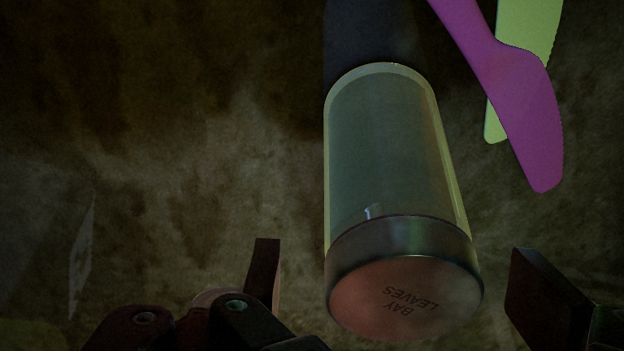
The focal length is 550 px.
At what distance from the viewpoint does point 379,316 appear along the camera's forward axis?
15.6 cm

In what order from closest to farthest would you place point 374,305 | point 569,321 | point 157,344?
point 157,344, point 569,321, point 374,305

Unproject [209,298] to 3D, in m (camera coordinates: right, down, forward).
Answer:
(-0.024, 0.029, 0.129)

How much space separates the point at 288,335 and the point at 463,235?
65 mm

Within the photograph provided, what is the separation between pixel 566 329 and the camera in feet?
0.424

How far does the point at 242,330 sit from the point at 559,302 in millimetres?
79

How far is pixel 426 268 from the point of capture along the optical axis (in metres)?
0.141

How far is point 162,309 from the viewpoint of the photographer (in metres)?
0.113

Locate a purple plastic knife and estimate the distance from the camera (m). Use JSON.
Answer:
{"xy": [520, 99], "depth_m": 0.206}

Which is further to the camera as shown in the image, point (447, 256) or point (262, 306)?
point (447, 256)

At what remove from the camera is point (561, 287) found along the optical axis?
0.137m

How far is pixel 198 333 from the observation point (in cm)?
11.5

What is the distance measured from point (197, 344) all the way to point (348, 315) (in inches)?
2.23

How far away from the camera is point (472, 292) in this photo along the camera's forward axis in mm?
148

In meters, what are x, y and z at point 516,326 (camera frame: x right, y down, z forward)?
(0.059, 0.044, 0.158)

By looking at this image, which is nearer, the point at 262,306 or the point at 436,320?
the point at 262,306

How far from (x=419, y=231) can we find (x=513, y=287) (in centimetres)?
4.2

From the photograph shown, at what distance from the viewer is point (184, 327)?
11.7 cm
